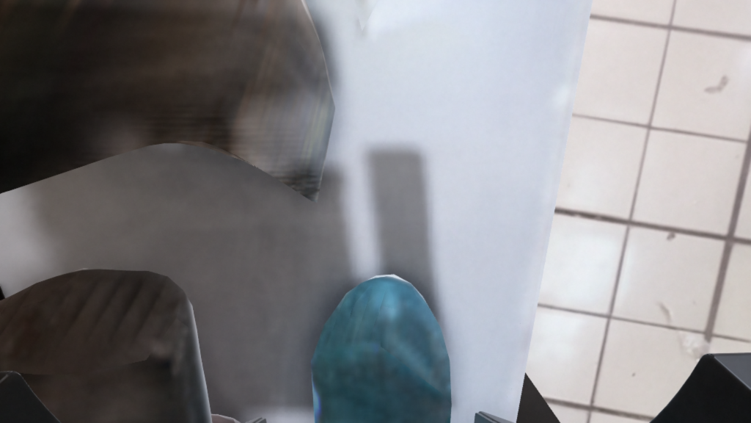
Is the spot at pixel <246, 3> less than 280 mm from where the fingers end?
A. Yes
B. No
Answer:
A
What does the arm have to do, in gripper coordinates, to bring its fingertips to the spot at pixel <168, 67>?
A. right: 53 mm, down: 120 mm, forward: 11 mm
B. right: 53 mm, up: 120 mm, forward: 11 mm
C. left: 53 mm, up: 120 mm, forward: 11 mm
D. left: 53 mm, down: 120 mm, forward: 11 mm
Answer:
C
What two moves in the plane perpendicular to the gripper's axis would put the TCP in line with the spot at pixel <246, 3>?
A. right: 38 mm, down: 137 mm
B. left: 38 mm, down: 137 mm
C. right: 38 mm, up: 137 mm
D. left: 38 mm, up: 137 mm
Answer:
D
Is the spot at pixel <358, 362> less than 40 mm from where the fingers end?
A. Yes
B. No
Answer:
A
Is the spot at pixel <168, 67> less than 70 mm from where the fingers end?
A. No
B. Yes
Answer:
A
